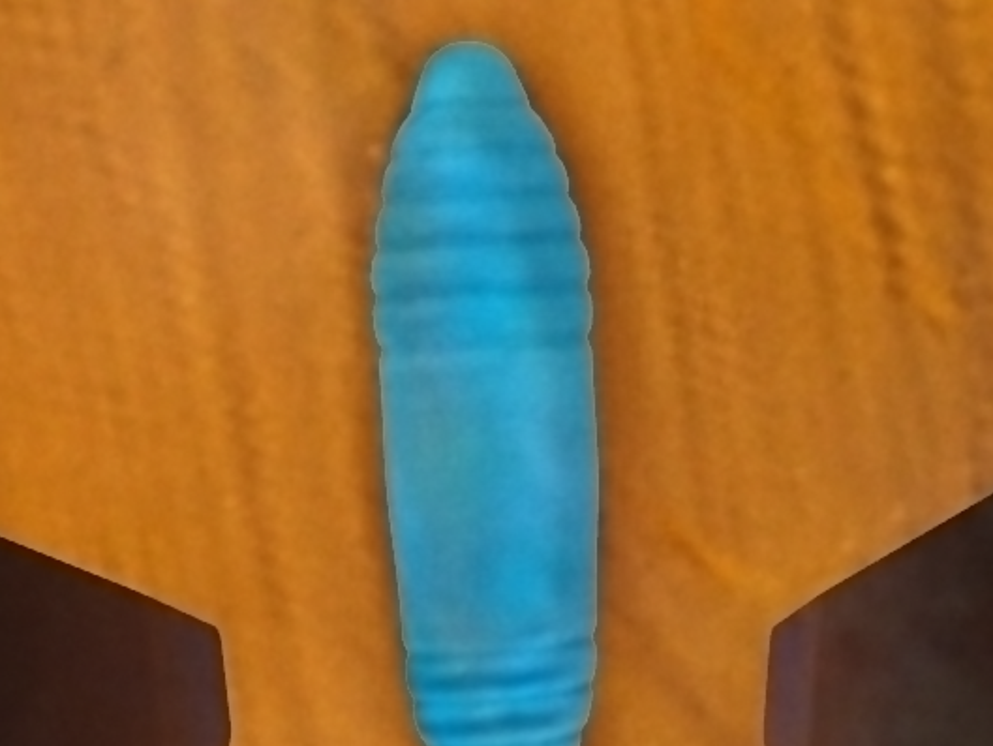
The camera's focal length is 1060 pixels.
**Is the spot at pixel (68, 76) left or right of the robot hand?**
I'm going with left.

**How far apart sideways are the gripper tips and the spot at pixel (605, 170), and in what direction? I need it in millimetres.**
11 millimetres right, approximately.

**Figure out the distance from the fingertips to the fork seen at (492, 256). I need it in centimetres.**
It measures 4.0 centimetres.

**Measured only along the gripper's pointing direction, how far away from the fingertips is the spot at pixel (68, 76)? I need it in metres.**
Looks like 0.048 metres.

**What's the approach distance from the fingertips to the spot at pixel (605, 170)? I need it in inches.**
Approximately 1.8 inches.

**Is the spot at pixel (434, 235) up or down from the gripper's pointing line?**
The gripper should go up.

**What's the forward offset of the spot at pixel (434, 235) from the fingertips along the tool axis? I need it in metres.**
About 0.027 metres, forward only.

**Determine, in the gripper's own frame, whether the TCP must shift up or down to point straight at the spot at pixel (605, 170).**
The gripper should go up.

